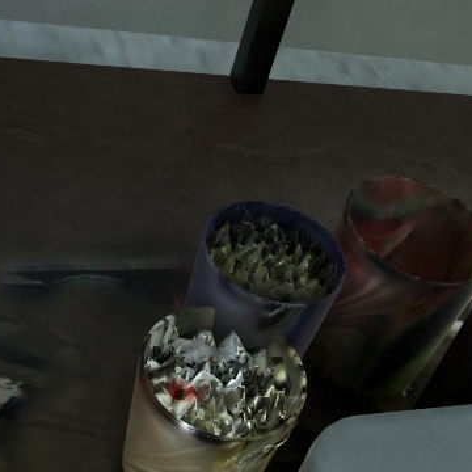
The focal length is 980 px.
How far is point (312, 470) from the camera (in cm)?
81.7
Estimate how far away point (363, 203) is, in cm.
112.0
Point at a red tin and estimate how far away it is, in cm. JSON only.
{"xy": [414, 249], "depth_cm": 117.7}
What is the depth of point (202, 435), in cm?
83.3
